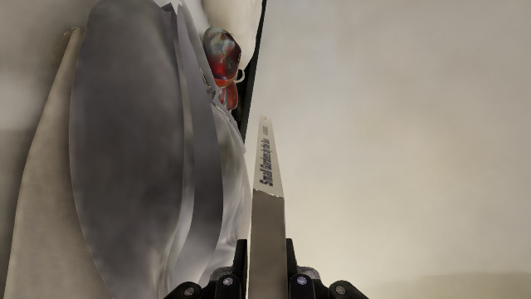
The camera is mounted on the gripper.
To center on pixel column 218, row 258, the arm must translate left.
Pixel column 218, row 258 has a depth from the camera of 31.3 centimetres.
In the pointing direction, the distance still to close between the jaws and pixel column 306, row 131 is 40.5 centimetres.
